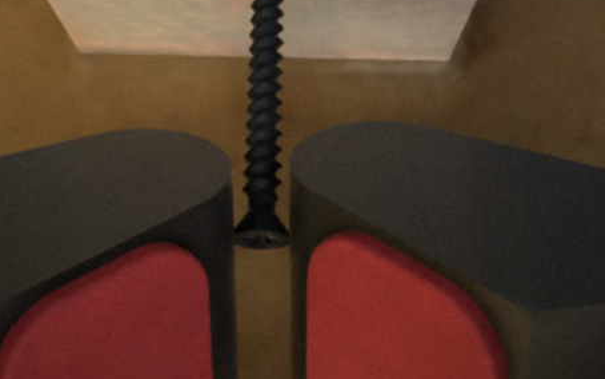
Tell me the distance from the viewpoint to the spot at pixel (121, 8). Reply in plain English. The spot at pixel (121, 8) sits 17.3 cm from the camera.
Distance of the spot at pixel (193, 176) from the lens? Reply in plain English. The spot at pixel (193, 176) lies at roughly 12.6 cm from the camera.
How far does the camera sit from the black screw @ (261, 214)? Reply in plain English. In this image, the depth of the black screw @ (261, 214) is roughly 13.5 cm.
Find which of the spot at pixel (221, 291) and the spot at pixel (480, 31) lies farther from the camera. Reply in plain English. As for the spot at pixel (221, 291) and the spot at pixel (480, 31), the farther away is the spot at pixel (480, 31).
What's the depth of the spot at pixel (36, 180) in this frame? Reply in plain English. Relative to the camera, the spot at pixel (36, 180) sits at a depth of 12.5 cm.
How far from the camera would you say the spot at pixel (381, 154) is? Reply in plain English. The camera is separated from the spot at pixel (381, 154) by 13.2 cm.
How far off is the spot at pixel (159, 319) from whoever took this picture? Reply in plain English. Measured from the camera, the spot at pixel (159, 319) is 11.8 cm away.
